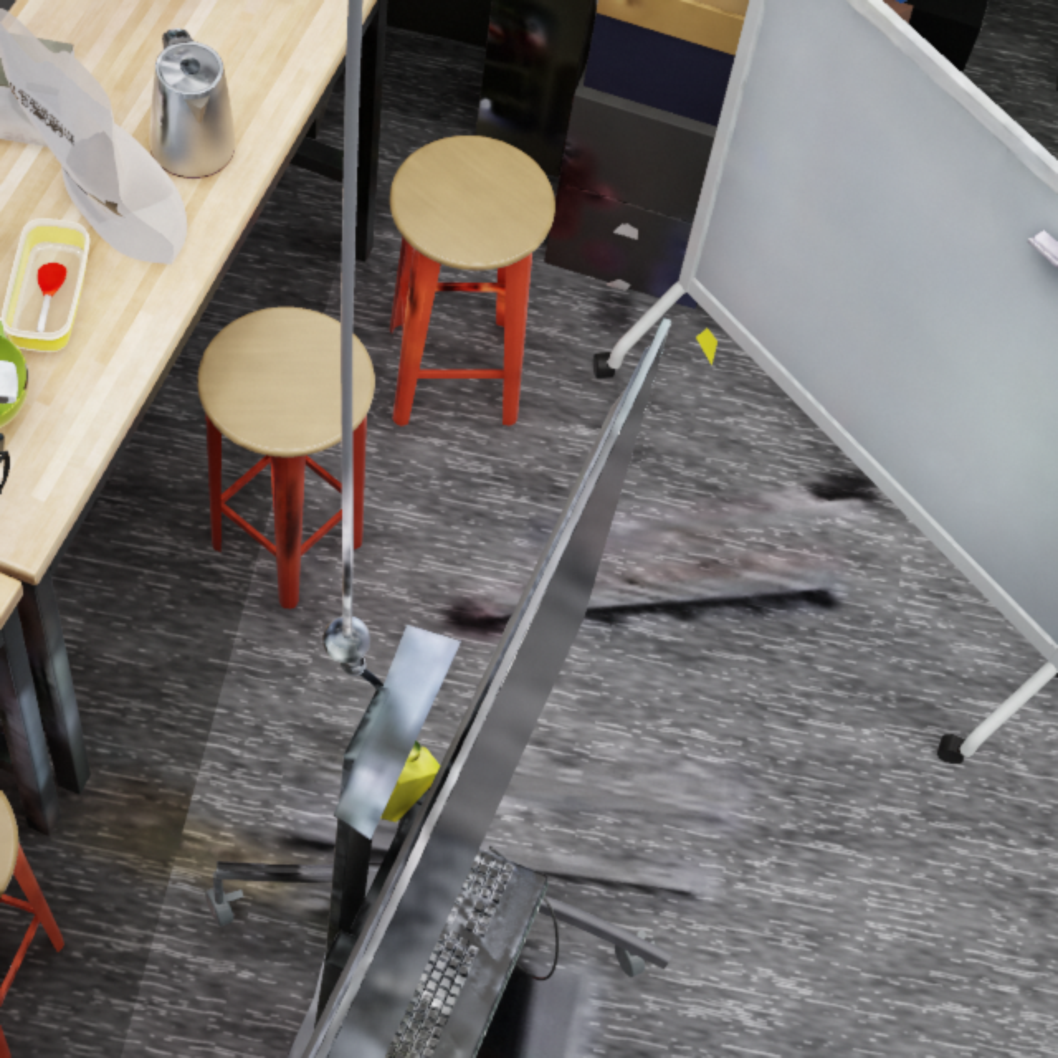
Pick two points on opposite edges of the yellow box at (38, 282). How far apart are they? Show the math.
Real size ~ 12.6 cm
Endpoints: (10, 276), (81, 293)
Apparent size = sqrt((81 - 10)**2 + (293 - 276)**2) = 73 px
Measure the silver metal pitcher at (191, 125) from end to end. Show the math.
Real size ~ 25.3 cm
Endpoints: (191, 39), (191, 178)
Apparent size = 178 - 39 = 139 px
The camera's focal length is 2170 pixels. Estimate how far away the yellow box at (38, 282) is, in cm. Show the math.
Distance = focal length * real size / apparent size = 2170 * 12.6 / 73 = 374.5 cm
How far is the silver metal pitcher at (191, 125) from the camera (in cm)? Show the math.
Distance = focal length * real size / apparent size = 2170 * 25.3 / 139 = 395.0 cm
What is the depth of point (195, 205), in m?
3.923
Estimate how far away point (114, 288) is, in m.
3.818
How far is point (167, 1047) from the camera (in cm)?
414.2
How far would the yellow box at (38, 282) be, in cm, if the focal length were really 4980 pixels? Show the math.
Distance = focal length * real size / apparent size = 4980 * 12.6 / 73 = 859.6 cm
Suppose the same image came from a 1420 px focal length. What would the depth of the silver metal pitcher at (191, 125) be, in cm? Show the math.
Distance = focal length * real size / apparent size = 1420 * 25.3 / 139 = 258.5 cm
